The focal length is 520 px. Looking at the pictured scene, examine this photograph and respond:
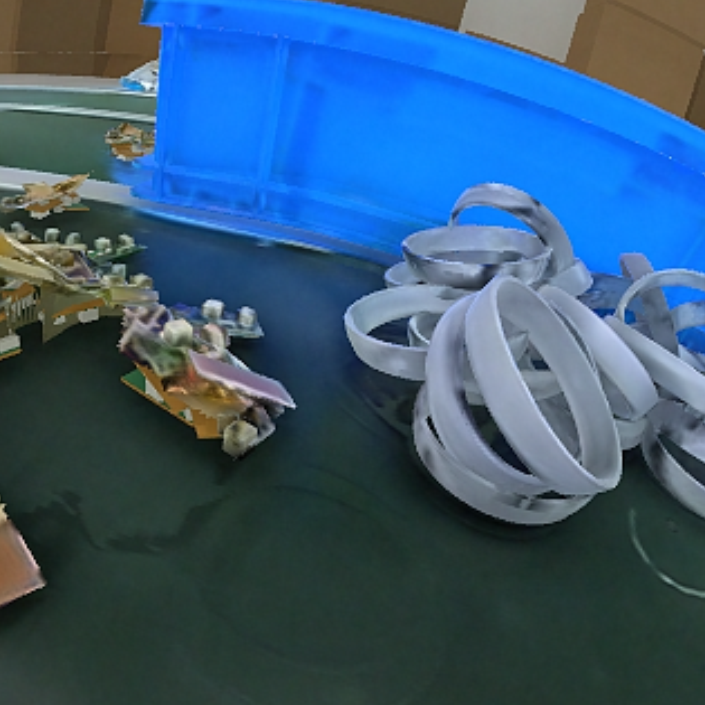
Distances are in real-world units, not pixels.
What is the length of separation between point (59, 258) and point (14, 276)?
32 mm

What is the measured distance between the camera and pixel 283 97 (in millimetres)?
242

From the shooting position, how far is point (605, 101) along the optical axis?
20.1 cm

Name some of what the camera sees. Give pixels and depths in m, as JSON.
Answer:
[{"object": "grey ring", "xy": [509, 298], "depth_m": 0.143}]

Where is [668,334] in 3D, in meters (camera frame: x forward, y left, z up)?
(0.197, -0.136, 0.009)

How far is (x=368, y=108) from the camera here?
244 millimetres

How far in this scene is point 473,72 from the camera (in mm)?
209

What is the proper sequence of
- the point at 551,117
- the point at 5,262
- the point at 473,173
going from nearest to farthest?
the point at 5,262, the point at 551,117, the point at 473,173

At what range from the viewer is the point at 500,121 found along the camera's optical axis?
234 millimetres

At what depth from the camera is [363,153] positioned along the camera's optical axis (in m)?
0.264

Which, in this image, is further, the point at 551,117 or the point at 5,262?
the point at 551,117

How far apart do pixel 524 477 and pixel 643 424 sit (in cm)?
7.9

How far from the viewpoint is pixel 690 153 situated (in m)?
0.203

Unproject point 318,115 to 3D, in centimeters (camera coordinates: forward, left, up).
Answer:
(25.0, 1.7, 12.3)

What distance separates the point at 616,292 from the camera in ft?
0.815

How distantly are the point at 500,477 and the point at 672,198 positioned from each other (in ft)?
0.663

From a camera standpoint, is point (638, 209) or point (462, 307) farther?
point (638, 209)

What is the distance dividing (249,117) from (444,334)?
179mm
